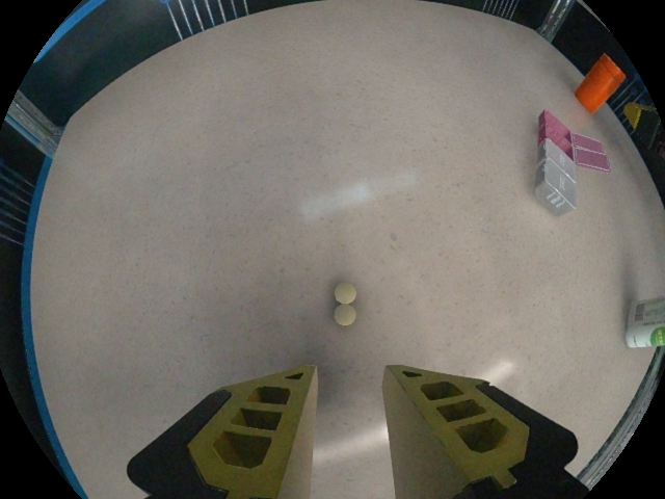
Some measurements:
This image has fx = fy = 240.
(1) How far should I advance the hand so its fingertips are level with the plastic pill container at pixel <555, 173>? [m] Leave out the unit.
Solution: 0.064
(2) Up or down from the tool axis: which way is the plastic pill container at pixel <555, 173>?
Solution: up
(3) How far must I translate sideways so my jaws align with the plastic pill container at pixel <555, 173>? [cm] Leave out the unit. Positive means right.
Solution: 16.1
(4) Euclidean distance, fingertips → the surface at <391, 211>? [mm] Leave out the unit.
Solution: 93
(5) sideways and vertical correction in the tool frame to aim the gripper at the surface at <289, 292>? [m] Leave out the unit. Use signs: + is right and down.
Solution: [-0.029, -0.014]
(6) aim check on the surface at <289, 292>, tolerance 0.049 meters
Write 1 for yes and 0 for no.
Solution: 1
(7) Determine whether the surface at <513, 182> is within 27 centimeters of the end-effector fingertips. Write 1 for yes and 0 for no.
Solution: 1
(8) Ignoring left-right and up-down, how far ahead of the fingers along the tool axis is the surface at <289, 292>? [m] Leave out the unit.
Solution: 0.047
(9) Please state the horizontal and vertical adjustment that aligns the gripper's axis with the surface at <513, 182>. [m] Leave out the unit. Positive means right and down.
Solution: [0.133, -0.080]
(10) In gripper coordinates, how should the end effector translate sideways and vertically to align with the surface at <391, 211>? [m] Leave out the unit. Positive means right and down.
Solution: [0.028, -0.054]
